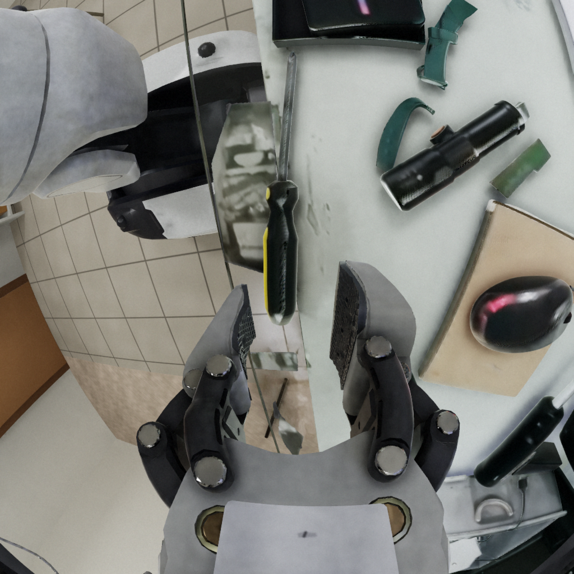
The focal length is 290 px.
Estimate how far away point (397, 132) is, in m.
0.15
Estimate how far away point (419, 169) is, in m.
0.14
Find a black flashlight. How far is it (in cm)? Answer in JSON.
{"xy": [469, 146], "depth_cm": 12.7}
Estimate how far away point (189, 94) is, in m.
0.67
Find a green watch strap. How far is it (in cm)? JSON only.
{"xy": [440, 51], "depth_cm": 11.9}
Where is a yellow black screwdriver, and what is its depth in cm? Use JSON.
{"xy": [280, 311], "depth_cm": 20.2}
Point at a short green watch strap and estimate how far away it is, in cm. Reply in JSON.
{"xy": [390, 149], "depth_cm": 15.7}
